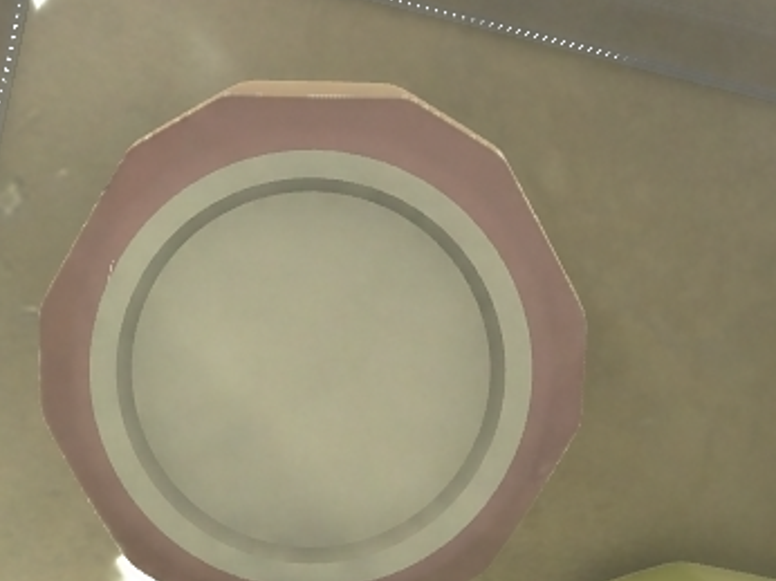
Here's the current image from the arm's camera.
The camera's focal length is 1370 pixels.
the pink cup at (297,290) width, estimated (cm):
7
